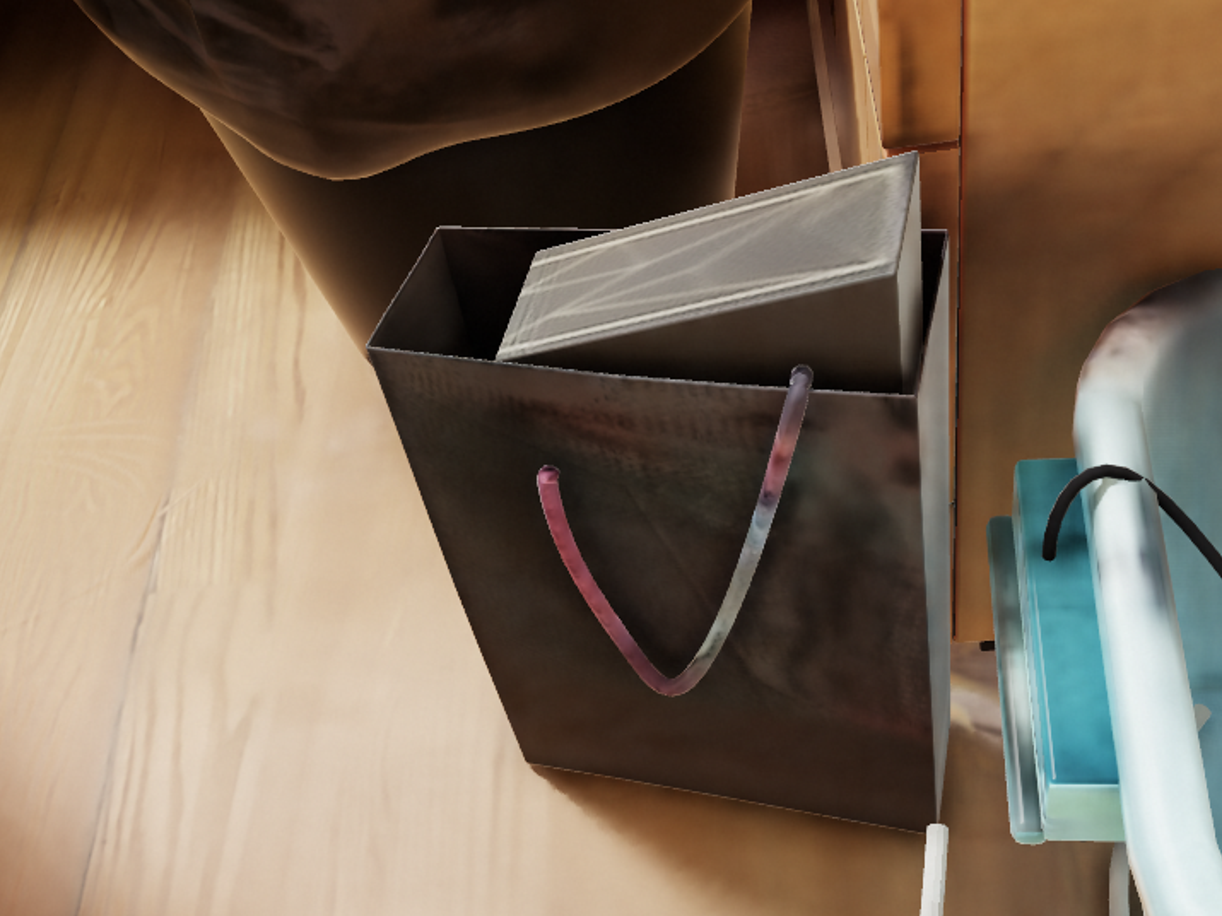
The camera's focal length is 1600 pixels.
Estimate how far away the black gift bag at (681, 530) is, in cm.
47.8
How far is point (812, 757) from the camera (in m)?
0.531
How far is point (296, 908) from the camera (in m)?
0.578
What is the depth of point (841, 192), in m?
0.402
